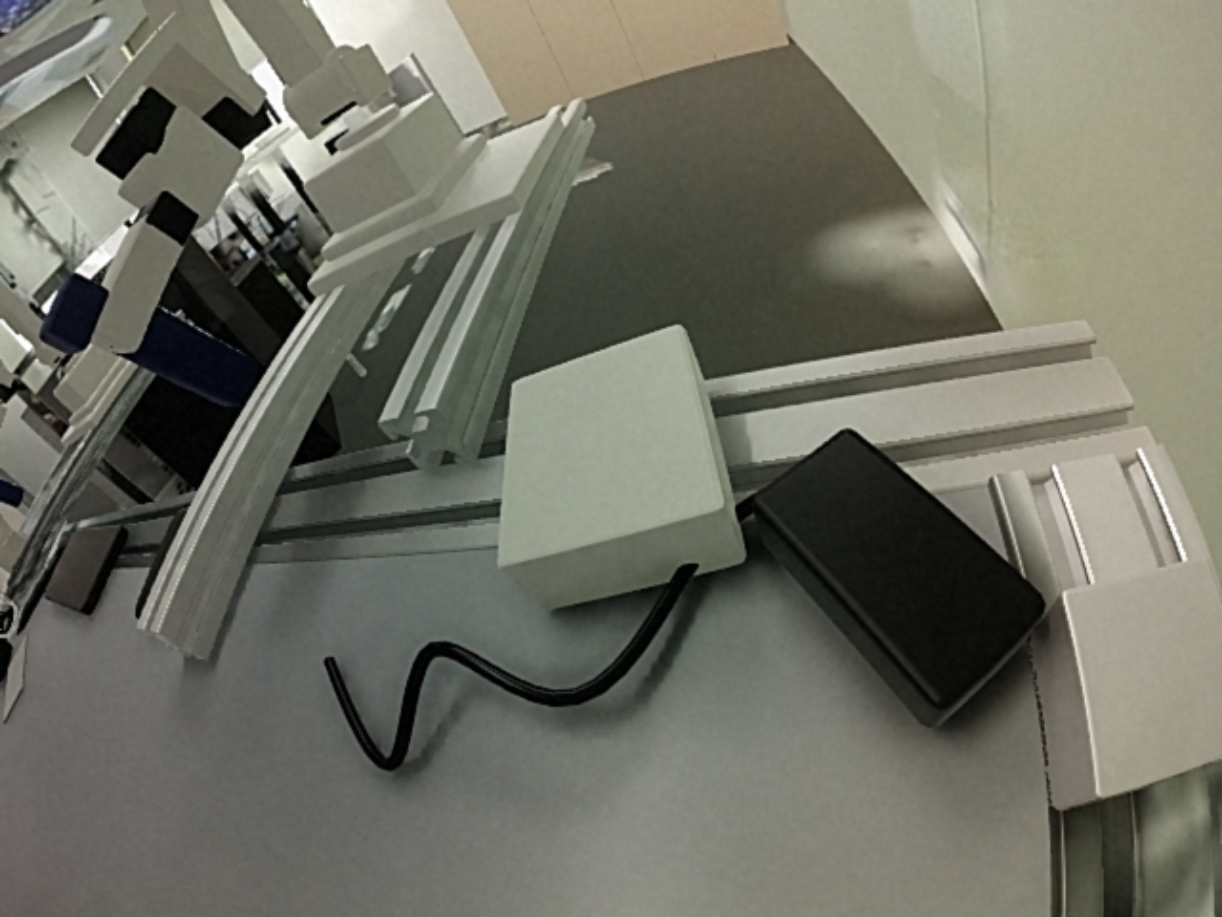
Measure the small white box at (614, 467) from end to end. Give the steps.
Real size ~ 6.0 cm
Opposite edges: (502, 496), (719, 441)
Size in pixels = sqrt((719 - 502)**2 + (496 - 441)**2) = 224 px
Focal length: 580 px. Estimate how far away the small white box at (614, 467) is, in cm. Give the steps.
Distance = focal length * real size / size in pixels = 580 * 6.0 / 224 = 15.5 cm
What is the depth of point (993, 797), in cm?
8.8
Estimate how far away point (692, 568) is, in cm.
14.4
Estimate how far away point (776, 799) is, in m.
0.108
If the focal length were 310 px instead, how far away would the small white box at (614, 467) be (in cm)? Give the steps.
Distance = focal length * real size / size in pixels = 310 * 6.0 / 224 = 8.3 cm
